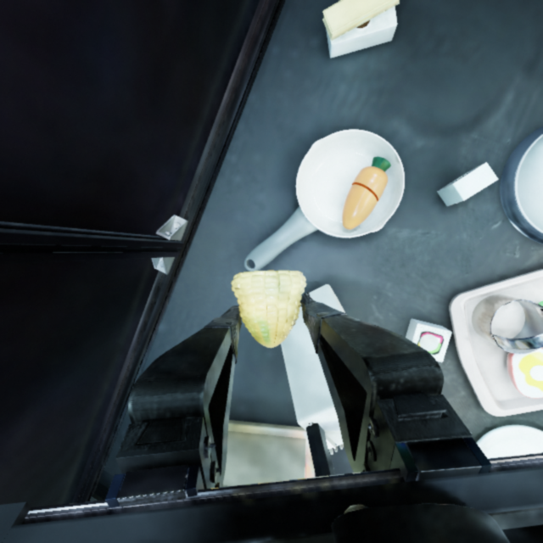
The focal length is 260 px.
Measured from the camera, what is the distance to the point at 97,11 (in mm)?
163

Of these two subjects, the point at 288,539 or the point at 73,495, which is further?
the point at 73,495

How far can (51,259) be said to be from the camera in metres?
0.179

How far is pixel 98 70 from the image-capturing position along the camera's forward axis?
0.178 meters

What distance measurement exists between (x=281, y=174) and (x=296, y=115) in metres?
0.072

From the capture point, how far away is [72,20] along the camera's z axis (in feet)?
0.503

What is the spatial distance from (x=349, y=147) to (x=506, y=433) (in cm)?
37.7

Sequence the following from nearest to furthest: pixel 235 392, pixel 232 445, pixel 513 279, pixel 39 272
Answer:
pixel 39 272
pixel 513 279
pixel 232 445
pixel 235 392

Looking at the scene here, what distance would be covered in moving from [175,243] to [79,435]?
0.292m

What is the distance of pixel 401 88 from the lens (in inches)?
11.89

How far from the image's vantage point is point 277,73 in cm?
32.4

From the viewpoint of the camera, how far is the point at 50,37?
0.147m

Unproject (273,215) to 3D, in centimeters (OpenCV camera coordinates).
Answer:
(0.3, -7.2, 33.9)

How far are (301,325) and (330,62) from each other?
0.310 meters

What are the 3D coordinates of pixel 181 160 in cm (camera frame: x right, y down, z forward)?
(-10.4, -12.7, 30.3)

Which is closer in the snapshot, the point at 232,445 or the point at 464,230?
the point at 464,230

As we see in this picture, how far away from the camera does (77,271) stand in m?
0.234
